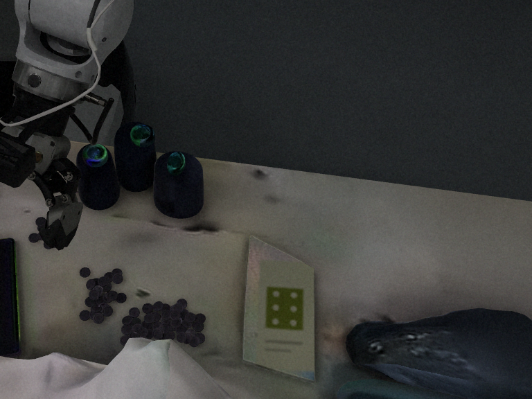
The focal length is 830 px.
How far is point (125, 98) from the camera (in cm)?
175.3
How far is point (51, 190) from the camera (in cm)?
84.8
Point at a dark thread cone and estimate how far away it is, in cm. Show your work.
Position in the image: (179, 203)
Edge pixels: (153, 184), (203, 184)
Size in pixels = 203 - 153 = 50 px
True size ≈ 6.9 cm
Depth = focal length * true size / size in pixels = 830 * 6.9 / 50 = 114.5 cm
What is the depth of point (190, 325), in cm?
110.1
